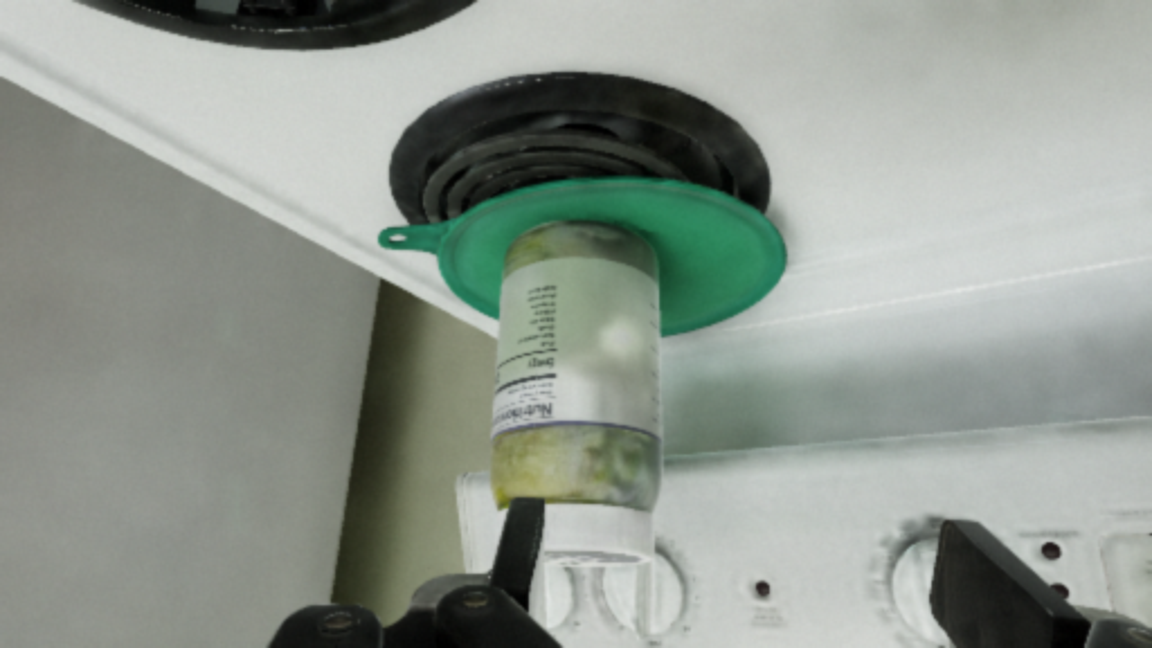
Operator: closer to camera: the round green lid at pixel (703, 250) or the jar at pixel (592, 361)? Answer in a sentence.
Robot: Between the round green lid at pixel (703, 250) and the jar at pixel (592, 361), the one closer to the camera is the jar.
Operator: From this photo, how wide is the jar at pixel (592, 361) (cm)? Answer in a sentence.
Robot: Width-wise, the jar at pixel (592, 361) comes in at 8.0 centimeters.
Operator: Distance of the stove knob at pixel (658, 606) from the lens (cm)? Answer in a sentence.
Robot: From the lens, the stove knob at pixel (658, 606) is about 42.1 centimeters away.
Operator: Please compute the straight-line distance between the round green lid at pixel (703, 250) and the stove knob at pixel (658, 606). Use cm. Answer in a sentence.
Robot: The distance separating the round green lid at pixel (703, 250) and the stove knob at pixel (658, 606) is roughly 19.9 centimeters.
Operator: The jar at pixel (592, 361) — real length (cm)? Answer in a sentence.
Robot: Tip to tip, the jar at pixel (592, 361) measures about 13.6 centimeters.
